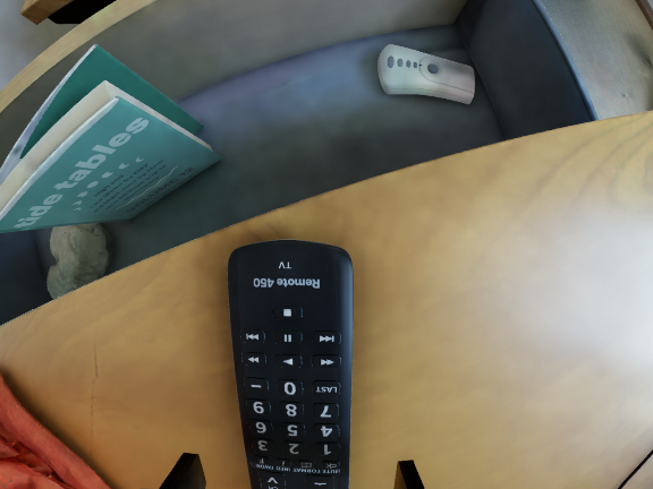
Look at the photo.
How far off is the green book seen at <103, 125> from whoever took this picture? Round it.
=> 15 cm
Which side would I find the white small remote control seen at <399, 66> on relative to my fingers, left or right?
=> right
Where does the green book seen at <103, 125> sit laterally compared with the fingertips? Round it.
=> 12 cm to the left
Vertical offset of the green book seen at <103, 125> w.r.t. gripper axis, gripper frame. Round it.
=> 17 cm up
Compute the up-down displacement of the white small remote control seen at <399, 66> from the gripper's pointing axis in the gripper's frame. Round it.
=> 30 cm up
what depth is the white small remote control seen at <399, 66> at
Round it.
=> 33 cm
Which one is the hand closer to, point <567, 104> or point <160, 171>?
=> point <160, 171>
